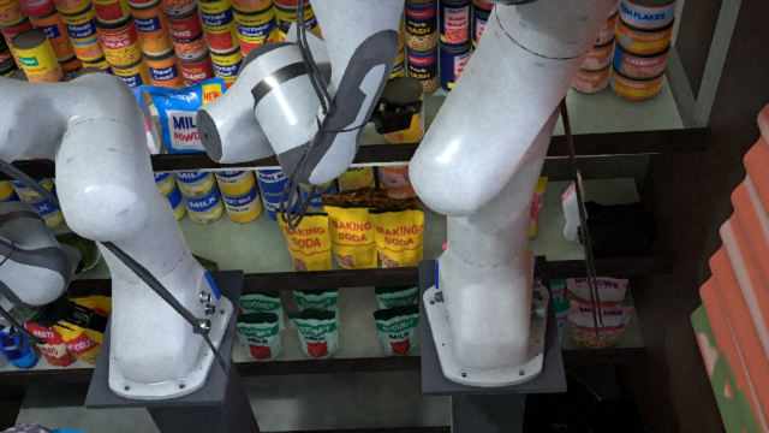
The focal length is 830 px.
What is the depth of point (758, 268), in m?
1.063
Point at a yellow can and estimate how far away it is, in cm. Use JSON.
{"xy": [28, 53], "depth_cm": 126.1}
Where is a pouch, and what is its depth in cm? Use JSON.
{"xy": [319, 345], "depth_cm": 170.9}
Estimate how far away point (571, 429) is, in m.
1.724
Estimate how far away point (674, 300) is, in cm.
146.5
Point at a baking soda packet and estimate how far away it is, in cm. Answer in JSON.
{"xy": [344, 229], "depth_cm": 145.1}
